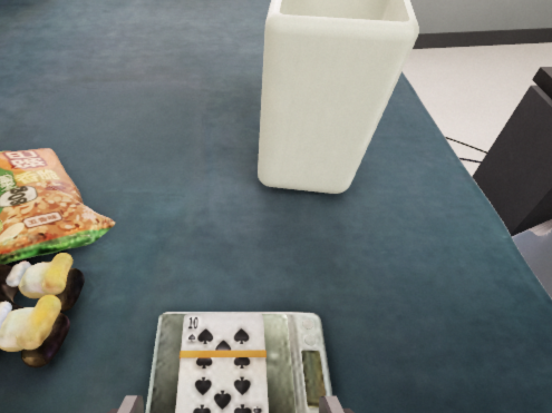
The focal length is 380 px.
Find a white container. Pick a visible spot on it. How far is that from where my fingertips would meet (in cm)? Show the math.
Where the fingertips would meet: pixel (231, 409), depth ≈ 17.4 cm
White container: pixel (325, 56), depth ≈ 28.2 cm
Forward = object depth − fingertip depth = 28.2 − 17.4 = 10.8 cm
Right of the fingertips ≈ 6.9 cm
Down from the fingertips ≈ -21.5 cm
Total distance = √(forward² + right² + down²) = √(10.8² + 6.9² + (-21.5)²) = 25.0 cm
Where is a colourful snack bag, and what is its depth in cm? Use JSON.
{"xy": [28, 205], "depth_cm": 35.9}
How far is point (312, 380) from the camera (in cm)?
26.5
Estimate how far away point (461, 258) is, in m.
0.35
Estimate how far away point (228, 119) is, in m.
0.49
